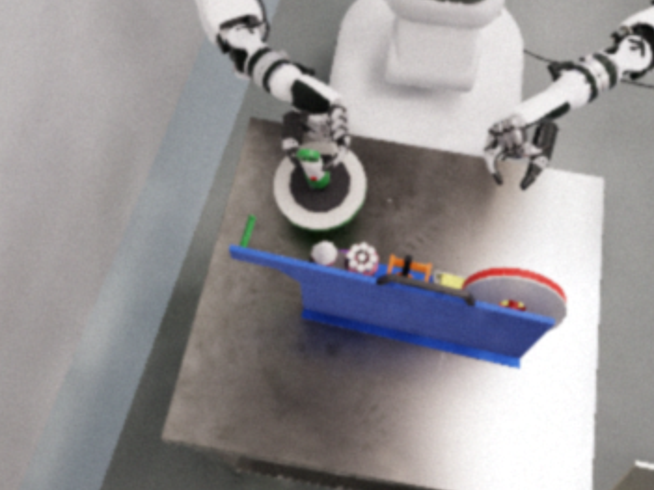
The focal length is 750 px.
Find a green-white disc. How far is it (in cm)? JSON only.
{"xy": [356, 181], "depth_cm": 114.4}
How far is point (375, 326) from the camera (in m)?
1.119
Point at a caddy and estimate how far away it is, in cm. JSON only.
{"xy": [435, 317], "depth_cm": 102.2}
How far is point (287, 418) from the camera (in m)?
1.063
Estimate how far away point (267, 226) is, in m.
1.186
